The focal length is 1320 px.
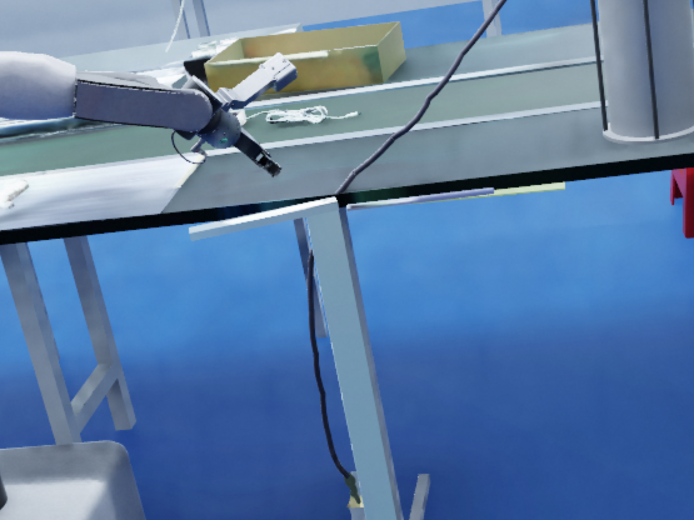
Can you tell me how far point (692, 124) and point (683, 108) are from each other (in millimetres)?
37

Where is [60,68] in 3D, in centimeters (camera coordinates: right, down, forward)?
(-39.5, -26.4, 183.3)

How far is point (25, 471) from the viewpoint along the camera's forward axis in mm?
2491

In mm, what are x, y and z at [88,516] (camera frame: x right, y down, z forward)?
(-455, 452, 2316)

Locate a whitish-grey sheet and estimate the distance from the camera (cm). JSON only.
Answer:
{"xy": [68, 188], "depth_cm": 249.5}

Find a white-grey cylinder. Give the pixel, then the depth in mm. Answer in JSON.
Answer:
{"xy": [667, 114], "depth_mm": 2129}

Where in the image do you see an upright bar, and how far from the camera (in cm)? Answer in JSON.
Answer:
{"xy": [359, 408], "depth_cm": 228.2}

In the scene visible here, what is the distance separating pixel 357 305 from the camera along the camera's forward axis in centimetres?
229.4

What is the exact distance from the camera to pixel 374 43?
9.853 ft

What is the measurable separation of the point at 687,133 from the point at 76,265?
1.48m

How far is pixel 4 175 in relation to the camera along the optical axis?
2685 mm

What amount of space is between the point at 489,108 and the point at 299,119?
1.260ft

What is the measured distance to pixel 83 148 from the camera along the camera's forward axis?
278.2 cm

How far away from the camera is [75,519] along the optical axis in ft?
7.53

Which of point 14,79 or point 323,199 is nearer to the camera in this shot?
point 14,79

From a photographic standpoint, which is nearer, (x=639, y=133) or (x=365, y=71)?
(x=639, y=133)

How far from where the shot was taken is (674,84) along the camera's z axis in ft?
6.94

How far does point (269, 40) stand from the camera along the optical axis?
3073 millimetres

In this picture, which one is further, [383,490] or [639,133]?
[383,490]

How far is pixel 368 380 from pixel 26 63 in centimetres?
81.0
